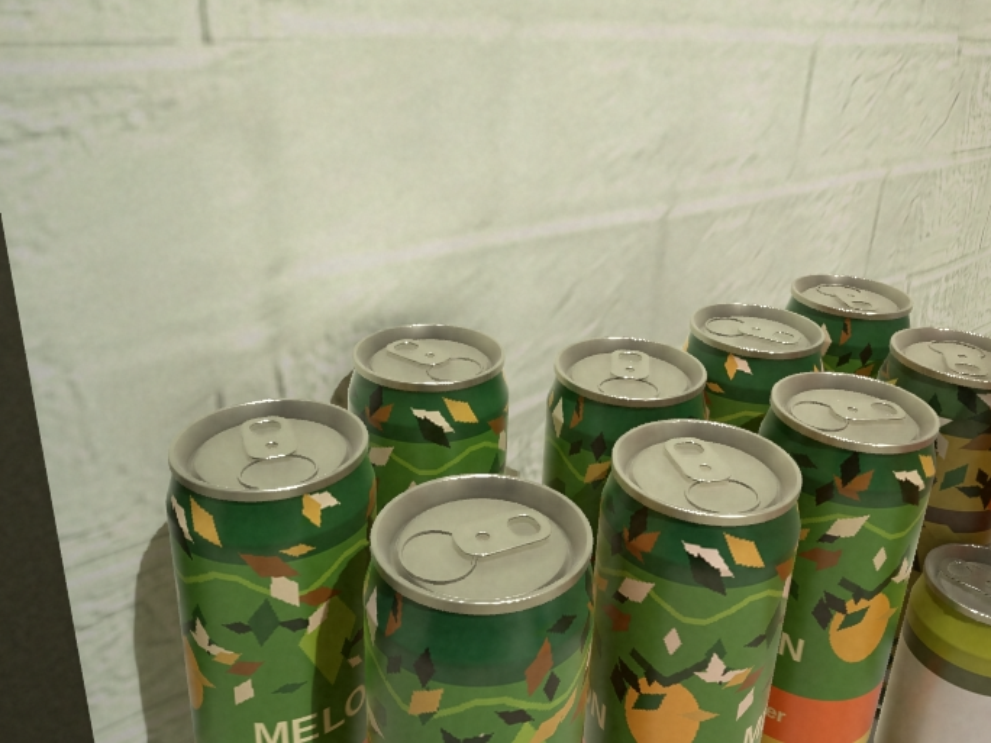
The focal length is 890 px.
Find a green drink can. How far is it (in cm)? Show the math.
Pixel: (462, 633)
Edge pixels: (364, 608), (595, 608)
Apparent size = 595 - 364 = 231 px
Physical size ≈ 5.1 cm
Depth = focal length · physical size / apparent size = 890 · 5.1 / 231 = 19.6 cm
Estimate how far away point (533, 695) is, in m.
0.188
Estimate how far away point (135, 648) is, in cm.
29.6
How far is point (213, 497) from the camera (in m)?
0.211
